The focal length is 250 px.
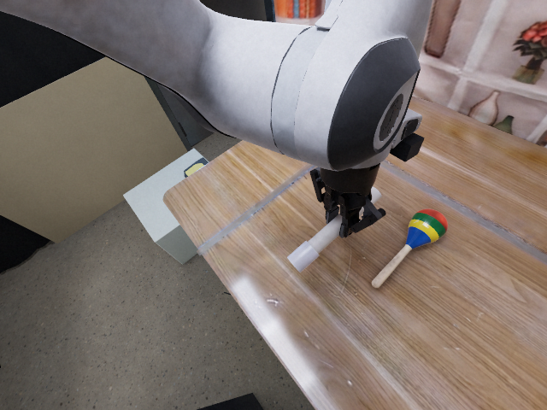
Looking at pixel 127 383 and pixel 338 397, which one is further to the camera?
pixel 127 383

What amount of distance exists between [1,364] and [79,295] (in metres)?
0.453

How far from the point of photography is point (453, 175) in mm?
578

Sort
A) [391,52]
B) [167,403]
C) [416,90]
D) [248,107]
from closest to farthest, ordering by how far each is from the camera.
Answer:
[391,52] → [248,107] → [416,90] → [167,403]

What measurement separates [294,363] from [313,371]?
1.27 inches

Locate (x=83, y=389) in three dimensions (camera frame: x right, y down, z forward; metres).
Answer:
(-0.918, 0.889, 1.228)

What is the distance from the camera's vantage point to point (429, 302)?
0.444 meters

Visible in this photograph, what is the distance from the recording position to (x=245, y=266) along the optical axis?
0.529m

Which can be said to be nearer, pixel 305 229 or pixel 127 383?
pixel 305 229

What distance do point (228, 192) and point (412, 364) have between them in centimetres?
49.9

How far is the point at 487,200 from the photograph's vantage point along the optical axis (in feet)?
1.751

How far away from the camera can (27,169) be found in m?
1.380

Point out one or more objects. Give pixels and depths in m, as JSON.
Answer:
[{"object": "white pipe", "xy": [313, 247], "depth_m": 0.423}, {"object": "colorful maraca", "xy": [419, 229], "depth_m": 0.471}]

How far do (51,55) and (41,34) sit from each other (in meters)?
0.084

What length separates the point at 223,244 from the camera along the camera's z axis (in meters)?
0.564

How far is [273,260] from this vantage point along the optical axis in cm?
52.7

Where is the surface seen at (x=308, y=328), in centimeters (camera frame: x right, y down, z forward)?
(6.3, 21.8, 44.9)

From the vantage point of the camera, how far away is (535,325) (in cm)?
40.6
